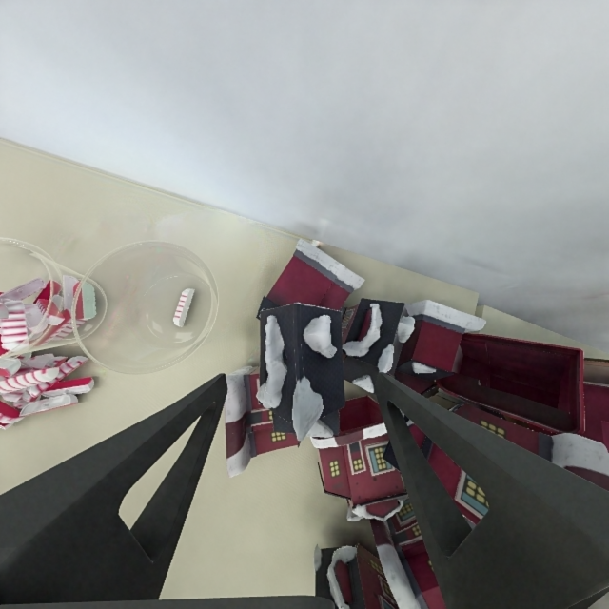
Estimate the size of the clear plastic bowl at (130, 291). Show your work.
Real size: about 14.5 cm
Edge pixels: (115, 249), (174, 365)
Size in the image = sqrt((174 - 115)^2 + (365 - 249)^2) = 130 px
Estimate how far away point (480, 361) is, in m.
0.234
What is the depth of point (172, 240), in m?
0.264
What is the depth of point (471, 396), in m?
0.178
